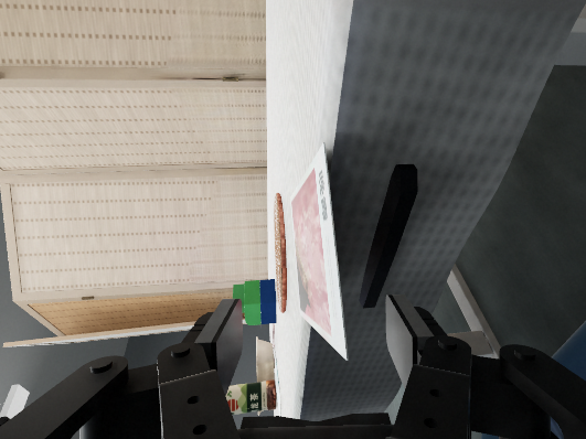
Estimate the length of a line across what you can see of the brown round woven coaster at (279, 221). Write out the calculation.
True span ≈ 14.8 cm
Opposite edges: (278, 193), (282, 313)
Span in pixels = √((282 − 278)² + (313 − 193)²) = 120 px
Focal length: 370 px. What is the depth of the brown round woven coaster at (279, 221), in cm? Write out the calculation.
Distance = focal length × true span / span in pixels = 370 × 14.8 / 120 = 45.6 cm
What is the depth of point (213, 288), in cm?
155.8
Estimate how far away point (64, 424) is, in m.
0.076
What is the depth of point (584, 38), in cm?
53.5
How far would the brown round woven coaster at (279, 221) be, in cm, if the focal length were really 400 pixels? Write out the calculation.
Distance = focal length × true span / span in pixels = 400 × 14.8 / 120 = 49.3 cm
